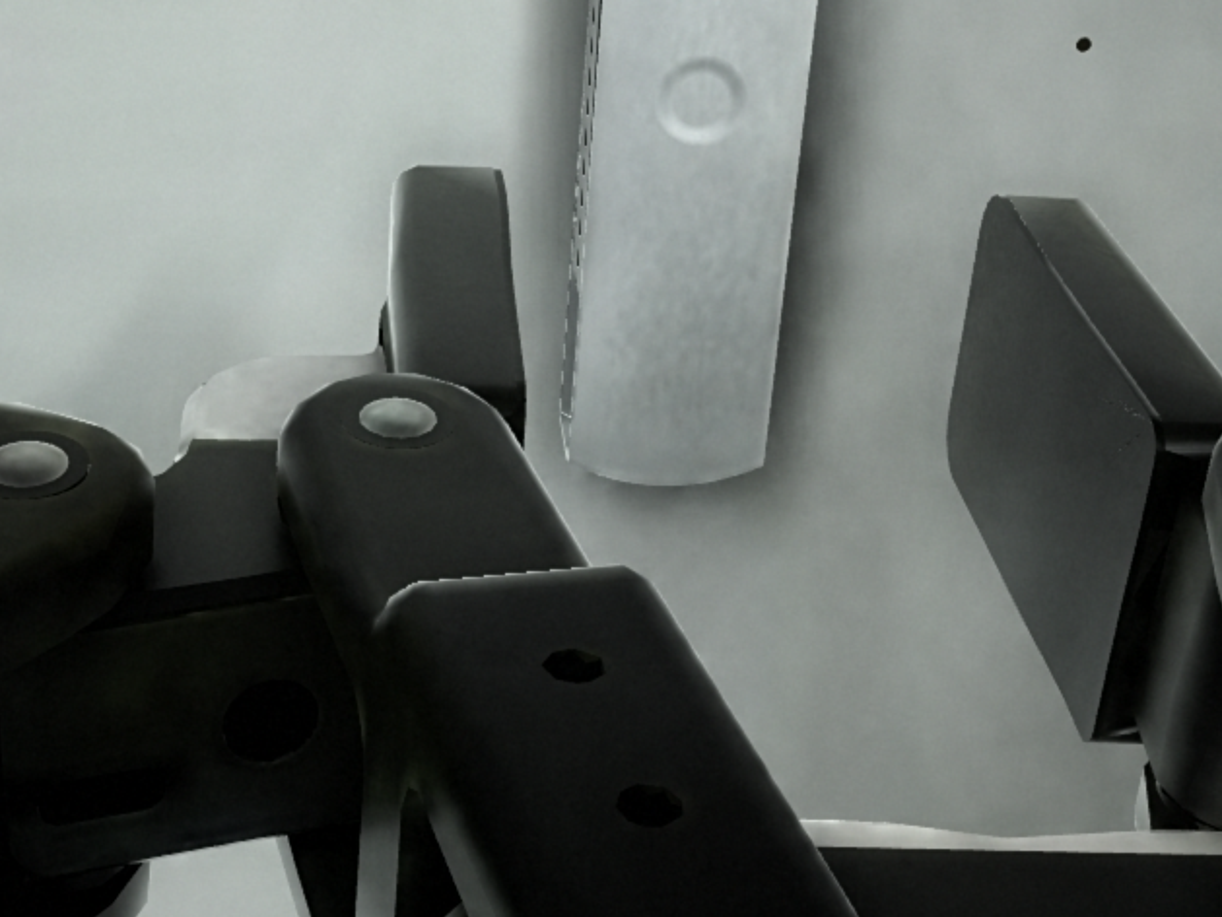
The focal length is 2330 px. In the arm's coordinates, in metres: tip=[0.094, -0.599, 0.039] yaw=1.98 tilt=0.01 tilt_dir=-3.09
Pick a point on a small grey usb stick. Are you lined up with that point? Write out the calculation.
Small grey usb stick: pixel (655, 228)
Where the gripper would land: (683, 183)
Offset right in the picture ≈ -0.002 m
Offset up in the picture ≈ -0.005 m
Picture right, in the arm's axes = (cos(yaw), sin(yaw)) = (cos(1.98), sin(1.98)) = (-0.398, 0.917)
Picture up, in the arm's axes = (-sin(yaw), cos(yaw)) = (-0.917, -0.398)
Move = offset right × picture right + offset up × picture up = -0.002 × (-0.398, 0.917) + (-0.005) × (-0.917, -0.398) = (0.005, 0.000) m
New position = tip + move = (0.094, -0.599) + (0.005, 0.000) = (0.099, -0.599) m
Length of the move = √(0.005² + 0.000²) = 0.005 m
Lined up (within 0.02 m)? 0.005 < 0.02, so yes
